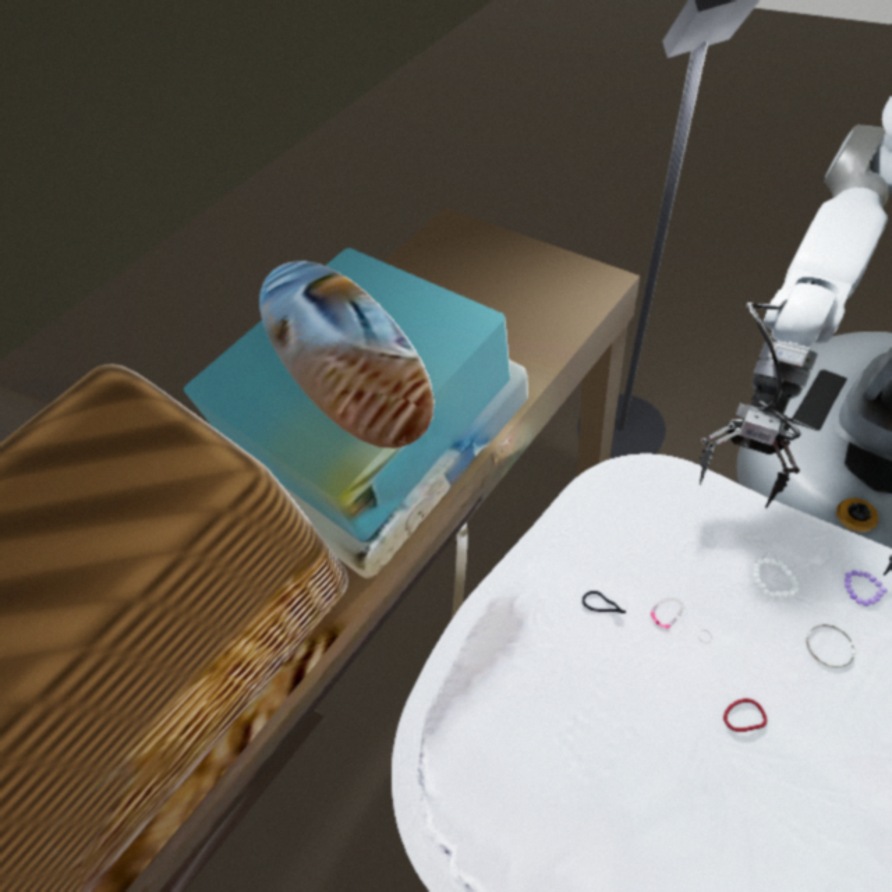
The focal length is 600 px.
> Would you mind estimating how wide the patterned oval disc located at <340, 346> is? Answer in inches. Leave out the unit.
5.8
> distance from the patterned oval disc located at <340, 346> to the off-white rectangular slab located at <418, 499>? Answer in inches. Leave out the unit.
9.0
